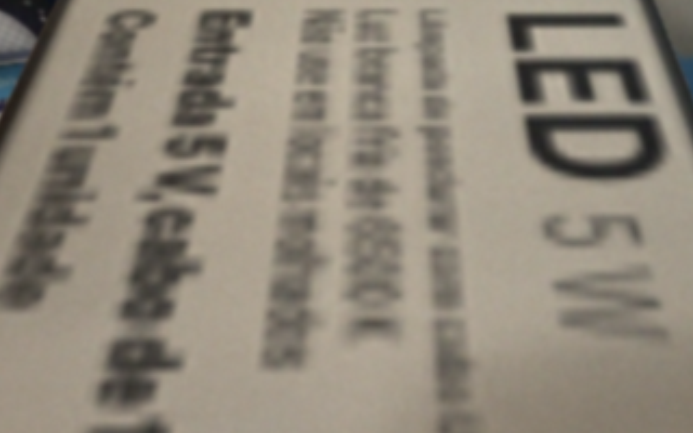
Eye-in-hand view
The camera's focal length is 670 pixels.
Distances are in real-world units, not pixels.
Question: how far is it point (440, 22) to point (208, 18)
Answer: ~2.3 centimeters

Question: Please tell me the depth of point (139, 388) as seen from the camera.
Answer: 4.3 centimeters.

Question: I need the actual distance from point (328, 68) to point (254, 150), not the on-screen one.
Answer: About 1.2 centimeters apart.

